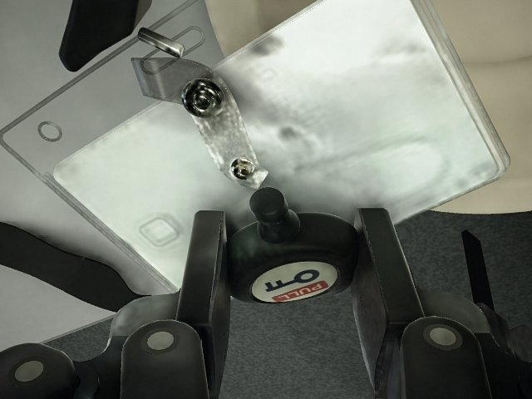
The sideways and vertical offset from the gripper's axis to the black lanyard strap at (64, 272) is 10 centimetres to the left and 9 centimetres down.
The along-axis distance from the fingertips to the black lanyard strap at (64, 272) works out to 11 centimetres.
